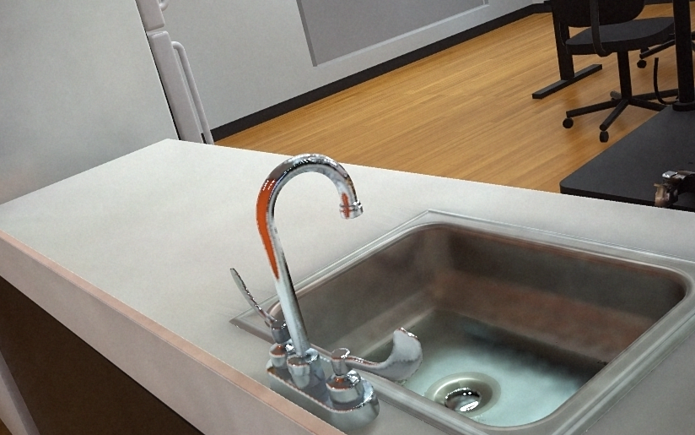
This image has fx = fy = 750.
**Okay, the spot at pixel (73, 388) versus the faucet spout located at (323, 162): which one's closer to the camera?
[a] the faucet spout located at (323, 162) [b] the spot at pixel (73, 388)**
[a] the faucet spout located at (323, 162)

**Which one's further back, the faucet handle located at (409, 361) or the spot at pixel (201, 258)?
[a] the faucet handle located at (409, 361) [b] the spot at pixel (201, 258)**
[b] the spot at pixel (201, 258)

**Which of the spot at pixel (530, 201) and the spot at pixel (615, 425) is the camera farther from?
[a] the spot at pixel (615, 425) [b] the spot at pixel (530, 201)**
[b] the spot at pixel (530, 201)

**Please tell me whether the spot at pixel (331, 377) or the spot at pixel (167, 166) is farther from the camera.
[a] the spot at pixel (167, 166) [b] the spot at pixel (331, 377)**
[a] the spot at pixel (167, 166)

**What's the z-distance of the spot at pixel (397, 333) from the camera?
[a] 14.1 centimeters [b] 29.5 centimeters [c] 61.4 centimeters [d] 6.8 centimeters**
[c] 61.4 centimeters

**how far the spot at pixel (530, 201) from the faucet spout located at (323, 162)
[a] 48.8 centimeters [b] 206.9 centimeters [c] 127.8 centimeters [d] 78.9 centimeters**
[a] 48.8 centimeters

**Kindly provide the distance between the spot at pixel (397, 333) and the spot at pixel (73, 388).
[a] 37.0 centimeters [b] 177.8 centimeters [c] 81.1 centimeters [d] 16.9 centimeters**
[c] 81.1 centimeters

